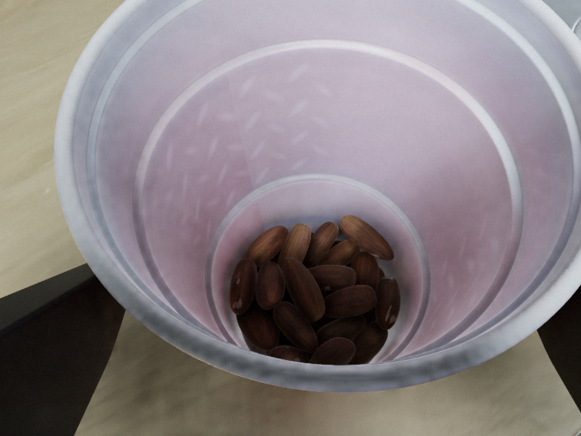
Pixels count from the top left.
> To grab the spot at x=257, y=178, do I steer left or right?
left
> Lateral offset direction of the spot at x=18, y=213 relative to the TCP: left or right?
left
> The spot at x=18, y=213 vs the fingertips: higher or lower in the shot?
higher
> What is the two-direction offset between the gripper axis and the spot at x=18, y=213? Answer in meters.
left 0.129; down 0.027
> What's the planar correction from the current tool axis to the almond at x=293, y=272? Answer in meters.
left 0.007; down 0.028
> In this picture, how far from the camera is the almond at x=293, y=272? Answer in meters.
0.169
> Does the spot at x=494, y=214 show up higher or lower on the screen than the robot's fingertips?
higher
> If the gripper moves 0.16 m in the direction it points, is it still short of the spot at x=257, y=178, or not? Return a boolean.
false
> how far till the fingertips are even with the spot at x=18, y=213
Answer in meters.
0.106
